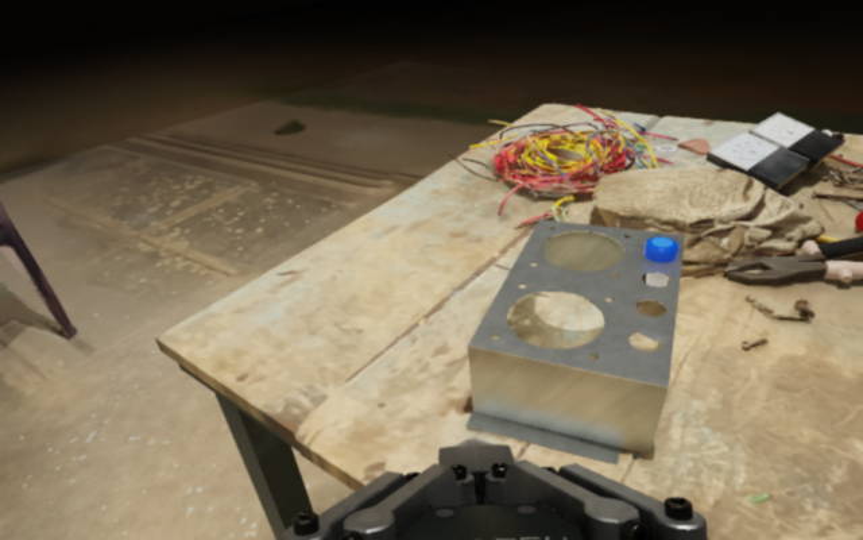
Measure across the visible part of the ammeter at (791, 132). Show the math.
Physical span ~ 9.6 cm
Endpoints: (769, 117), (826, 158)
Span in the image = sqrt((826 - 769)**2 + (158 - 117)**2) = 70 px
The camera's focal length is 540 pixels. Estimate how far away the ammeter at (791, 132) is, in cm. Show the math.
Depth = focal length * physical span / span in the image = 540 * 9.6 / 70 = 74.1 cm
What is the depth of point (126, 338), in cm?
180.7
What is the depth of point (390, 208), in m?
0.751
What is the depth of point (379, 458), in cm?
39.0
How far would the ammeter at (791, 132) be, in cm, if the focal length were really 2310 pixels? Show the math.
Depth = focal length * physical span / span in the image = 2310 * 9.6 / 70 = 316.8 cm
